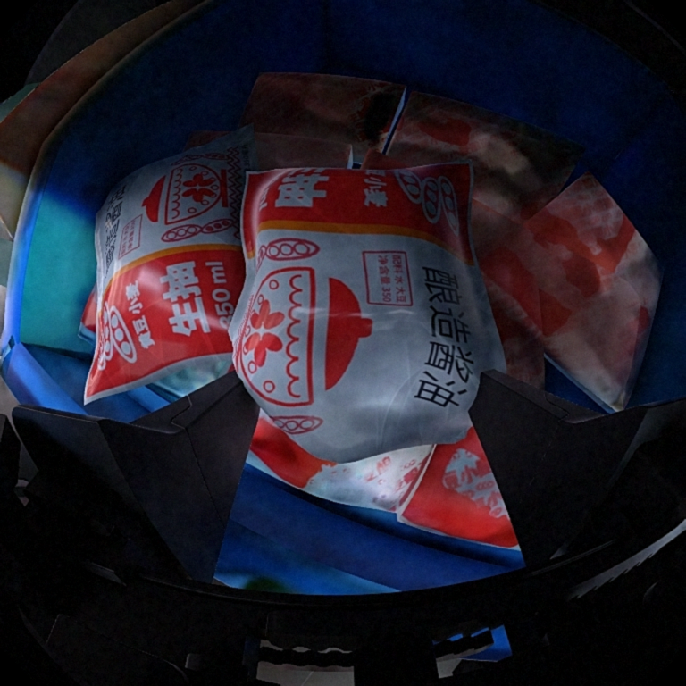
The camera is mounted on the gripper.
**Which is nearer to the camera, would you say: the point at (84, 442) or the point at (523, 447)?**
the point at (84, 442)

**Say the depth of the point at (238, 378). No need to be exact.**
9 cm

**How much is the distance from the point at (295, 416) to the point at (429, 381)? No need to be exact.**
4 cm

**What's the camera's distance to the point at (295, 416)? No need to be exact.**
9 cm

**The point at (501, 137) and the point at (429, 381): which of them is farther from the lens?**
the point at (501, 137)

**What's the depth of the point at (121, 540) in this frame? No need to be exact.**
4 cm

